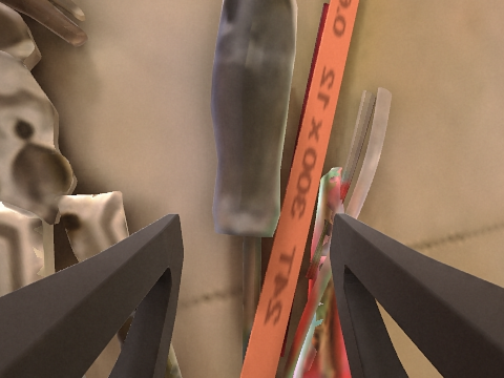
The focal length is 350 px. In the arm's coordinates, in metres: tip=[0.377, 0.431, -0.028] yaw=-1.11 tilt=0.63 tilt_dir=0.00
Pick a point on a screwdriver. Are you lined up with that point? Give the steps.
Screwdriver: at (244, 45)
Going straight down, the gripper lands at: (223, 223)
Error right in the image ≈ 0.006 m
Error up in the image ≈ 0.065 m
Image right, in the arm's axes = (cos(yaw), sin(yaw)) = (cos(-1.11), sin(-1.11)) = (0.445, -0.896)
Image up, in the arm's axes = (-sin(yaw), cos(yaw)) = (0.896, 0.445)
Move = error right × image right + error up × image up = 0.006 × (0.445, -0.896) + 0.065 × (0.896, 0.445) = (0.061, 0.024) m
Target = tip + move = (0.377, 0.431) + (0.061, 0.024) = (0.438, 0.455) m
Length of the move = √(0.061² + 0.024²) = 0.066 m
Lined up (within 0.02 m)? 0.066 ≥ 0.02, so no
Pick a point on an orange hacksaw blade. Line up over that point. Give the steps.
Orange hacksaw blade: at (329, 84)
Going straight down, the gripper lands at: (223, 223)
Error right in the image ≈ 0.053 m
Error up in the image ≈ 0.063 m
Image right, in the arm's axes = (cos(yaw), sin(yaw)) = (cos(-1.11), sin(-1.11)) = (0.445, -0.896)
Image up, in the arm's axes = (-sin(yaw), cos(yaw)) = (0.896, 0.445)
Move = error right × image right + error up × image up = 0.053 × (0.445, -0.896) + 0.063 × (0.896, 0.445) = (0.080, -0.019) m
Target = tip + move = (0.377, 0.431) + (0.080, -0.019) = (0.457, 0.412) m
Length of the move = √(0.080² + (-0.019)²) = 0.082 m
Already lined up (within 0.02 m)? 0.082 ≥ 0.02, so no
